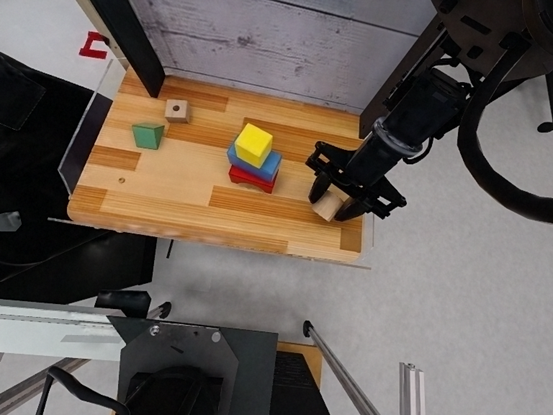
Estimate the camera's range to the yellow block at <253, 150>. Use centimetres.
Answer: 18.9 centimetres from the camera.
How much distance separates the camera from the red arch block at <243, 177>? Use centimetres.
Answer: Approximately 24.3 centimetres.
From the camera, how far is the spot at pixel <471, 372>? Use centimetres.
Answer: The camera is 75.2 centimetres from the spot at pixel <471, 372>.
